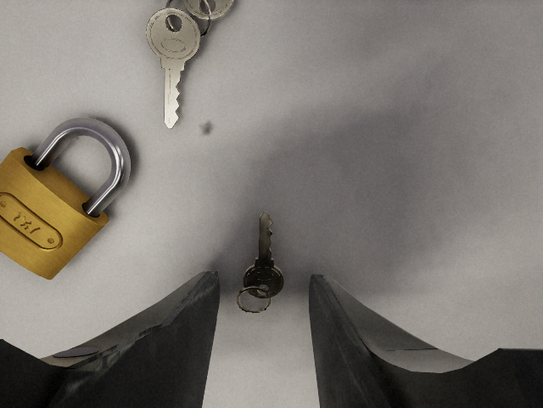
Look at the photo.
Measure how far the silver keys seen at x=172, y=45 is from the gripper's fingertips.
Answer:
About 8.3 centimeters straight-line.
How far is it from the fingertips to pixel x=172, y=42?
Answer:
That's about 8.4 centimeters.
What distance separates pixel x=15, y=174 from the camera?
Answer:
About 12.3 centimeters.
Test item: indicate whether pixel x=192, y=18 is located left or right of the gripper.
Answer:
I'd say left.
